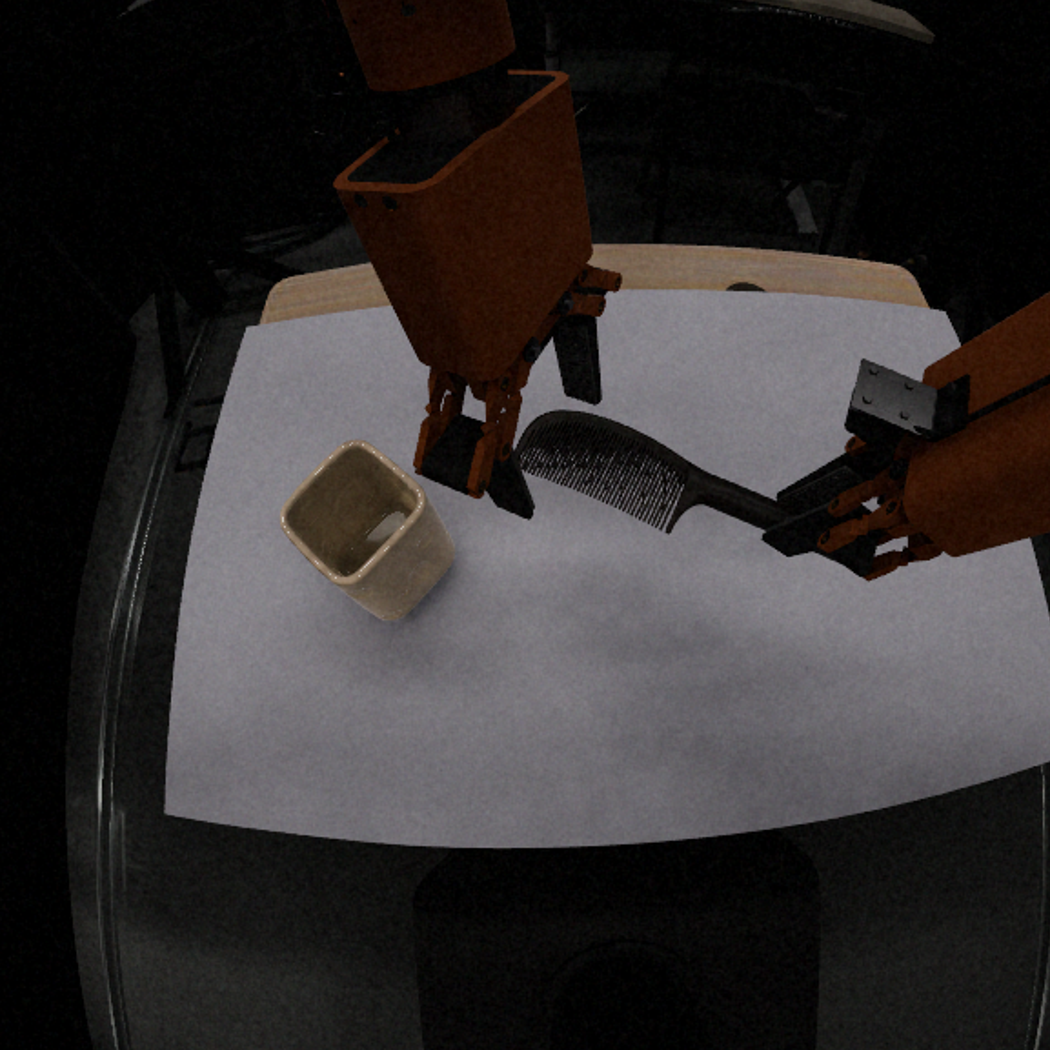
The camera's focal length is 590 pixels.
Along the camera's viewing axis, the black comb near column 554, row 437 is 35.1 cm out.
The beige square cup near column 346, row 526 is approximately 8.2 cm in width.
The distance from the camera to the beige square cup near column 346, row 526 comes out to 43.3 cm.
